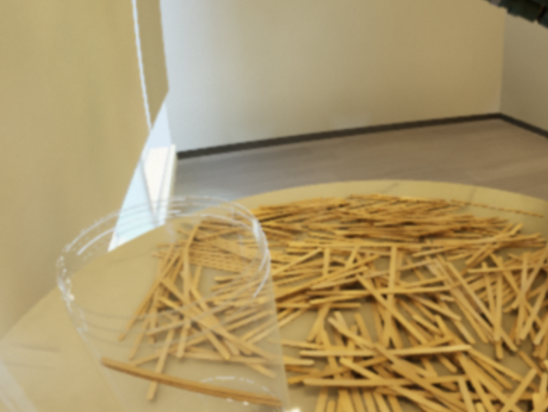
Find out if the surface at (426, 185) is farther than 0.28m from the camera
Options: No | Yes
Yes
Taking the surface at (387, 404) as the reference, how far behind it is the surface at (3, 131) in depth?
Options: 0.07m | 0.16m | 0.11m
0.16m
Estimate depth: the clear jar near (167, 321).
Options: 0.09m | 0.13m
0.13m
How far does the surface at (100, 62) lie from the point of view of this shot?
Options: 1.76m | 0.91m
0.91m
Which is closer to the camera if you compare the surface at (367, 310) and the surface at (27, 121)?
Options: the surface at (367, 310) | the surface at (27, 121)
the surface at (367, 310)
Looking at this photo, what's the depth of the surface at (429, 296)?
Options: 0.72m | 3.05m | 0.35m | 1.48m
0.35m
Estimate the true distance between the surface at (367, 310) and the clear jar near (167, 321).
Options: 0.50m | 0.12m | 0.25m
0.25m
